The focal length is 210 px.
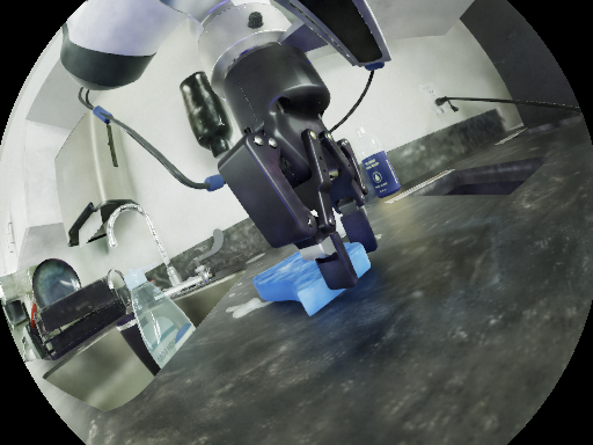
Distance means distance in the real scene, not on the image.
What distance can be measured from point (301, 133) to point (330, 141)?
0.03 meters

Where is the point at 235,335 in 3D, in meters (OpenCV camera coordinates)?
(-0.049, 0.090, 0.148)

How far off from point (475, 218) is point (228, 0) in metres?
0.27

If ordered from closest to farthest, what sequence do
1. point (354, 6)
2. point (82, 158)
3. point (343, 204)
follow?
point (354, 6), point (343, 204), point (82, 158)

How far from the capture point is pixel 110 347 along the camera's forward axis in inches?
14.80

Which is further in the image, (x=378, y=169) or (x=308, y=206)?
(x=378, y=169)

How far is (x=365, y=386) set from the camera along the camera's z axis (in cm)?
5.9

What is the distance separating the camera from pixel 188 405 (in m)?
0.07

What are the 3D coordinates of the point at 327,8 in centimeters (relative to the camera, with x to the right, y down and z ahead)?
(1.8, -12.2, 7.5)

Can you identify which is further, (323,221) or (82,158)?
(82,158)

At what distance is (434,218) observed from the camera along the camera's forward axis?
18.4 centimetres

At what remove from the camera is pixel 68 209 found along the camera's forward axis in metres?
0.42

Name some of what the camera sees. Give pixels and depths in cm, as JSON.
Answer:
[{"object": "round plate", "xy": [66, 276], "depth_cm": 40.1}, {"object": "black dish rack", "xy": [83, 298], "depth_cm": 42.6}, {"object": "clear soap bottle", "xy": [156, 314], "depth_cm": 20.8}, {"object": "faucet spout", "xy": [117, 212], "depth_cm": 43.9}, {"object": "blue sponge", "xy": [278, 287], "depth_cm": 17.4}, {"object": "faucet handle", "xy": [219, 238], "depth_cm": 53.7}]

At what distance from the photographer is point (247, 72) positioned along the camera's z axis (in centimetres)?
11.1

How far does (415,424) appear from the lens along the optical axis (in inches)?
1.33

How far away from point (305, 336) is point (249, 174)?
0.10 meters

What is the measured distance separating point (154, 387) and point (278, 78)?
23.0cm

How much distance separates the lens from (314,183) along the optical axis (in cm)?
12.0
